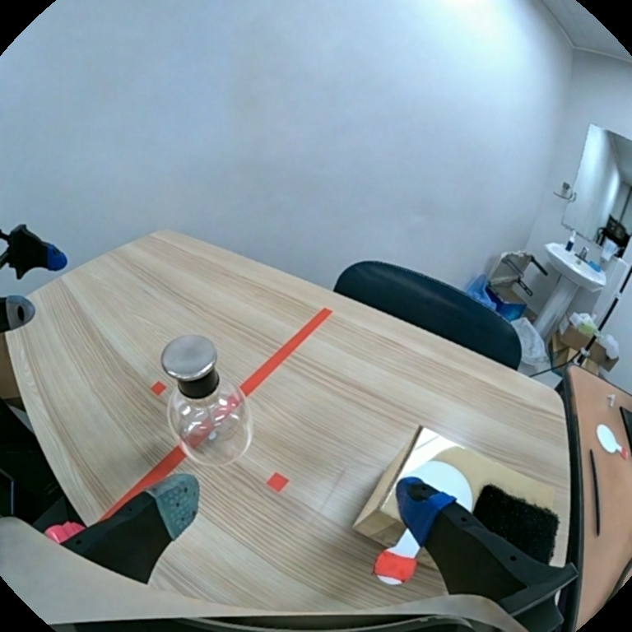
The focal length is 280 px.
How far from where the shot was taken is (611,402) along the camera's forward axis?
1.228 feet

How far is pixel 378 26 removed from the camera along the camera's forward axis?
62.0 centimetres

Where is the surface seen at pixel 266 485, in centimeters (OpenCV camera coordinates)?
(-5.6, 19.1, 27.6)

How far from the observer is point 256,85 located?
2.162ft

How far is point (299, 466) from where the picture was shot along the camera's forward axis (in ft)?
0.985

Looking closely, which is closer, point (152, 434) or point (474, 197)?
point (152, 434)

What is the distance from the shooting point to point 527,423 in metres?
0.362

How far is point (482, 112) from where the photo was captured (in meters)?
1.003

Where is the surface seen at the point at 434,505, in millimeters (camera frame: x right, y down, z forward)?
(44, 69, 81)

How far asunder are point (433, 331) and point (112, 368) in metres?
0.631

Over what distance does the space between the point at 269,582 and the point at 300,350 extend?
0.341m

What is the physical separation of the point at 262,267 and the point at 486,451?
1.955 feet

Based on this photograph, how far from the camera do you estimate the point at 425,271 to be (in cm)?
154.2

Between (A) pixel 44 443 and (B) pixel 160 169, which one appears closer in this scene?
(A) pixel 44 443

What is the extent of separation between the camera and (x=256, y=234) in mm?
994

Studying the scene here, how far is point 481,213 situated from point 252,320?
5.305ft

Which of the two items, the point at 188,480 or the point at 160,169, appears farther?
the point at 160,169

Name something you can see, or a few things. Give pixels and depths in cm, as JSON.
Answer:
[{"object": "brown cardboard box", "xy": [476, 467], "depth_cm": 20.6}, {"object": "white round paddle", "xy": [392, 565], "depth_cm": 14.1}, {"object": "clear round container", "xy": [222, 434], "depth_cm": 24.4}]
